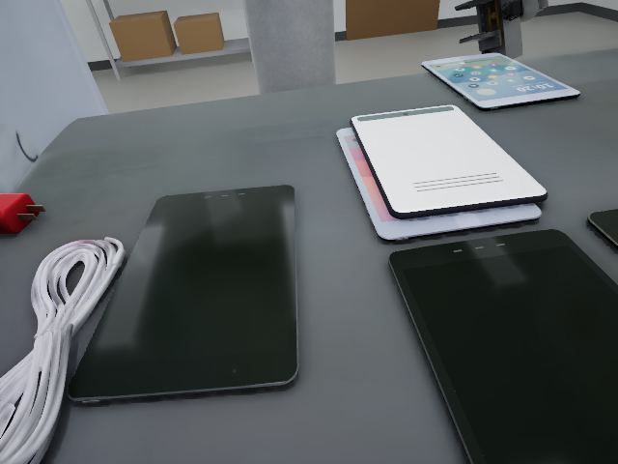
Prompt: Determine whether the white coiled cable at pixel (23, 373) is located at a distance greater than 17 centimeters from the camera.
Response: yep

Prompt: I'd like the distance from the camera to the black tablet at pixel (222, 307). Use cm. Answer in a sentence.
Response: The camera is 25.2 centimeters from the black tablet at pixel (222, 307).

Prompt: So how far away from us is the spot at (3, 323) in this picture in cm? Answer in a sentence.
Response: That's 26.6 centimeters.

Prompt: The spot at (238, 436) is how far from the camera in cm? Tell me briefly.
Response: Estimated at 19.4 centimeters.

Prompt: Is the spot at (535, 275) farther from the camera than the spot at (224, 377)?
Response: yep

